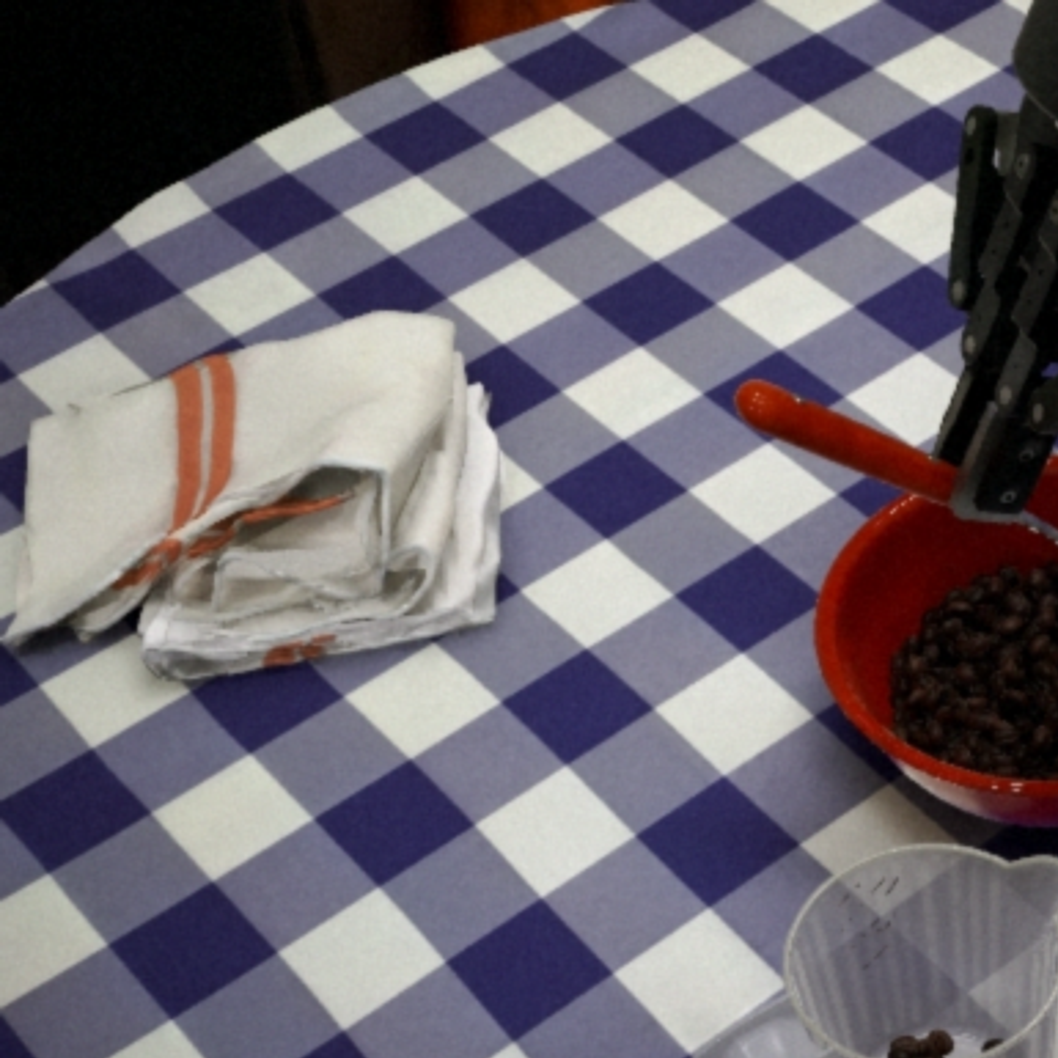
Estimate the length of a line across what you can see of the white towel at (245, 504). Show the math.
Physical size ≈ 19.0 cm
Endpoints: (21, 548), (502, 456)
Apparent size = √((502 - 21)² + (548 - 456)²) = 490 px
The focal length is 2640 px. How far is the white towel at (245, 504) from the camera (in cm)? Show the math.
Depth = focal length × physical size / apparent size = 2640 × 19.0 / 490 = 102.4 cm
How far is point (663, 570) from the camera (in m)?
1.023
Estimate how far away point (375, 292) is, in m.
1.162
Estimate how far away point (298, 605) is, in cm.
100.8
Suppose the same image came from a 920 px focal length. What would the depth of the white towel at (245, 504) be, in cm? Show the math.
Depth = focal length × physical size / apparent size = 920 × 19.0 / 490 = 35.7 cm
